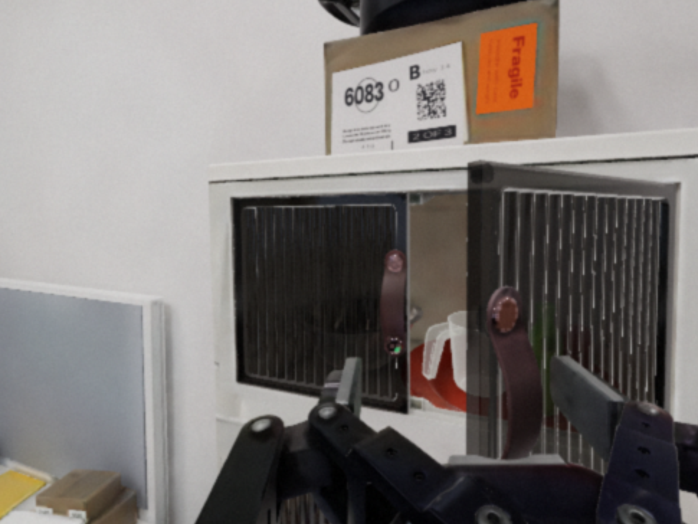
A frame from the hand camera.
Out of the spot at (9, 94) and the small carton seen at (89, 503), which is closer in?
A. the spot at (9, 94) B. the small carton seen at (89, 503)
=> B
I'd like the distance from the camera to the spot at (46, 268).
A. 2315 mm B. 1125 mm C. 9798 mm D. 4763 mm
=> B
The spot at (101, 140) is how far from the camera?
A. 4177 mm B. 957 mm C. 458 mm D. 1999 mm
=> B
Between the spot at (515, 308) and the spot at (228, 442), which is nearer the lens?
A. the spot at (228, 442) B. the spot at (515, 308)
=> B
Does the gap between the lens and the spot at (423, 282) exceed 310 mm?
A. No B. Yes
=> B
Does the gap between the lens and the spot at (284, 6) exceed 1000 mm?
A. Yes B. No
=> B
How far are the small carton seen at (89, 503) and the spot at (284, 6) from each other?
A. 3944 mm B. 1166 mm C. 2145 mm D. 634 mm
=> B
